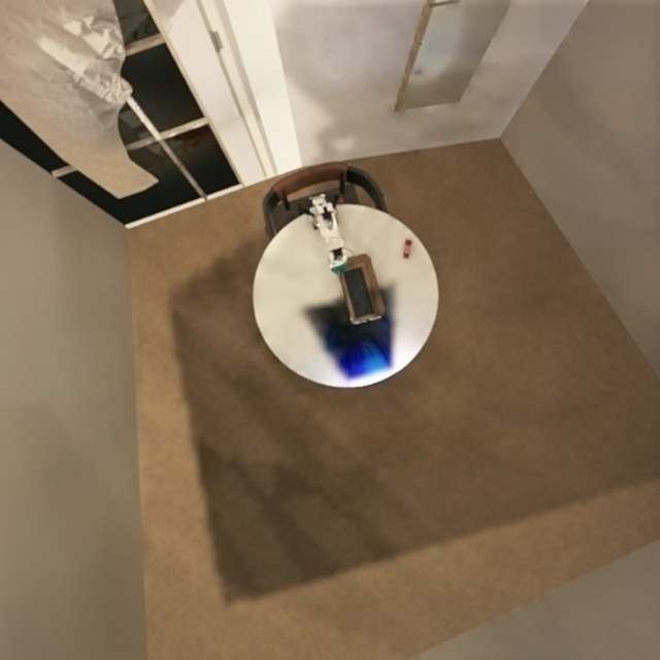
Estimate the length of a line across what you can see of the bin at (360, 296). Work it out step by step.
Actual size ≈ 14.7 cm
Edge pixels: (343, 292), (378, 283)
Size in pixels = √((378 − 343)² + (292 − 283)²) = 36 px
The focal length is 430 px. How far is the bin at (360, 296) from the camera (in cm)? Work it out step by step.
Depth = focal length × actual size ÷ size in pixels = 430 × 14.7 ÷ 36 = 175.6 cm
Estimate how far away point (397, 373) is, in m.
2.385
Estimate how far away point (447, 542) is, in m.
2.279
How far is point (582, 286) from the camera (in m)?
2.408
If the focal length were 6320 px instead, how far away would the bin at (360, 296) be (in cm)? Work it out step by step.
Depth = focal length × actual size ÷ size in pixels = 6320 × 14.7 ÷ 36 = 2580.7 cm
